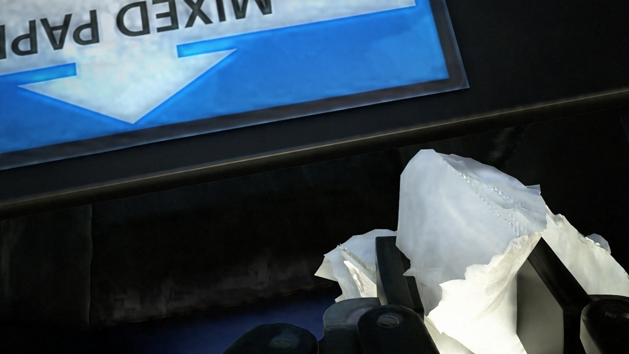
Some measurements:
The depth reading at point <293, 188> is 73.1 cm.
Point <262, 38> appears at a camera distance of 32.4 cm.
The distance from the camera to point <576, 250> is 19.6 cm.
